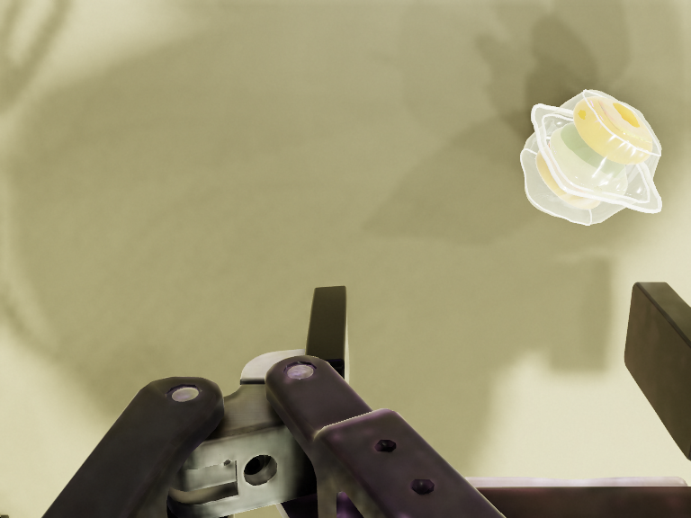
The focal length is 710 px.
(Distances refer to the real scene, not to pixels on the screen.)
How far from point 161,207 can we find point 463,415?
0.437 feet

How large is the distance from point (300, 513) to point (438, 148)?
5.62 inches

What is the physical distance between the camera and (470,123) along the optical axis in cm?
23.0

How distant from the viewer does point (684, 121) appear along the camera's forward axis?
0.227 m

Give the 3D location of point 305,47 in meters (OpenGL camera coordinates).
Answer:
(-0.013, 0.066, -0.223)

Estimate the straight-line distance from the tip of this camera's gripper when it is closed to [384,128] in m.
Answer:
0.085

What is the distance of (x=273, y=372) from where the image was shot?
0.118 meters

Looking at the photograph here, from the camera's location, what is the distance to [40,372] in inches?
10.47

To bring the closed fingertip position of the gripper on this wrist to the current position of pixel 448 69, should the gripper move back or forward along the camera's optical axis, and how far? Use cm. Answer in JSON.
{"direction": "forward", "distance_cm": 5.5}

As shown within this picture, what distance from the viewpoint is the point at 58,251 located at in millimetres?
249

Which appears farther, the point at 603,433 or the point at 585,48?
the point at 603,433

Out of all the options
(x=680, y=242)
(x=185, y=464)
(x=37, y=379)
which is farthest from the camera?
(x=37, y=379)

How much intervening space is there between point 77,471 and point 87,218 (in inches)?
6.45

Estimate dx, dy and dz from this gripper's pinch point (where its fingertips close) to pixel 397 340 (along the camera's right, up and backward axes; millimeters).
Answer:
(-14, -17, -87)

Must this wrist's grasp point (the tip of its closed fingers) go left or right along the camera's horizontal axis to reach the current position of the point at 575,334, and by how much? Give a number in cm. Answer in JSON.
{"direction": "right", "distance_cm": 4.9}

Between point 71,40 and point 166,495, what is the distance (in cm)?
17.4

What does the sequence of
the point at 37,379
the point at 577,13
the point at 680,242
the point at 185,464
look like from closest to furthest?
the point at 185,464 < the point at 577,13 < the point at 680,242 < the point at 37,379

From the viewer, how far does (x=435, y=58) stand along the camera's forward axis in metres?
0.223

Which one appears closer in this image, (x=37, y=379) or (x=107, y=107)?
(x=107, y=107)

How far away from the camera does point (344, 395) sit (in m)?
0.111

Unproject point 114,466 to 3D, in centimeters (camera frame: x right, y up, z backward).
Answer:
(-3.1, -2.8, -9.6)

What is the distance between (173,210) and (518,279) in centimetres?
12.1

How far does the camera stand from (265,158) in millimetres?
236

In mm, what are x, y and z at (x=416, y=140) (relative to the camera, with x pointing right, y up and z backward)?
(23, 38, -232)

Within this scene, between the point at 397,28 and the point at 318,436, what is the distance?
0.514 ft

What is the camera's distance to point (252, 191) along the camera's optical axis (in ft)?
0.786

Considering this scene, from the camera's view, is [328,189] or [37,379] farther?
[37,379]
